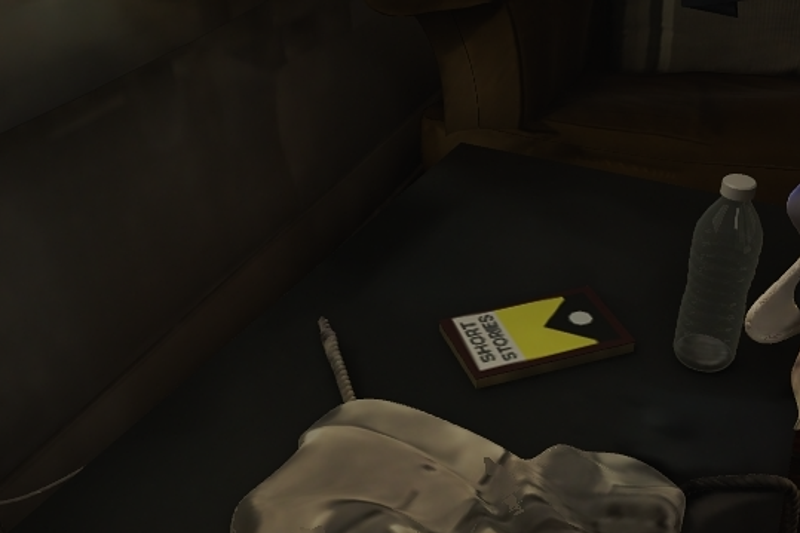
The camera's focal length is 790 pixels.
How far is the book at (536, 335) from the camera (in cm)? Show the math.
Actual size ≈ 17.9 cm
Edges: (455, 355), (615, 317)
Size in pixels = √((615 − 455)² + (355 − 317)²) = 164 px
Distance from the camera = focal length × actual size ÷ size in pixels = 790 × 17.9 ÷ 164 = 86.2 cm
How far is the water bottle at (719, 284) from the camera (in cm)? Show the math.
Actual size ≈ 5.6 cm
Edges: (687, 278), (747, 290)
Size in pixels = √((747 − 687)² + (290 − 278)²) = 61 px
Distance from the camera = focal length × actual size ÷ size in pixels = 790 × 5.6 ÷ 61 = 72.5 cm
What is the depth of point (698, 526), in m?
0.63
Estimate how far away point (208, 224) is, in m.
1.35
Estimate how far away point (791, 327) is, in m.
0.61
